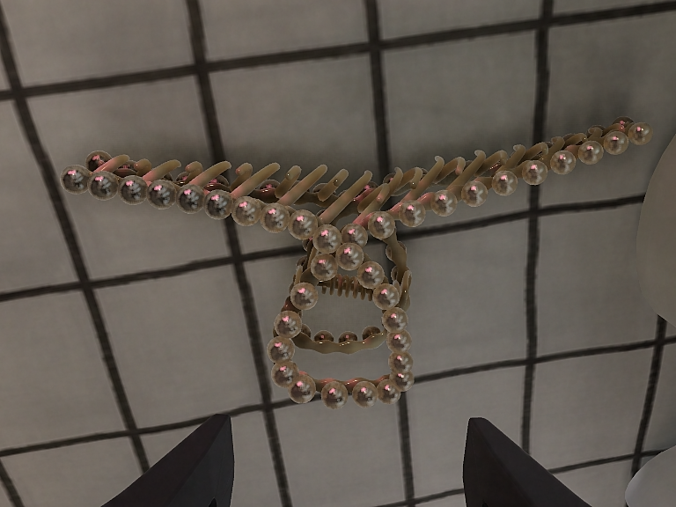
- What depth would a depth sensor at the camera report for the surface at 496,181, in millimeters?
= 122
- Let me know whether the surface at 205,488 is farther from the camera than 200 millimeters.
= no
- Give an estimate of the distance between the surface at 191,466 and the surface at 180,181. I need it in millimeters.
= 66
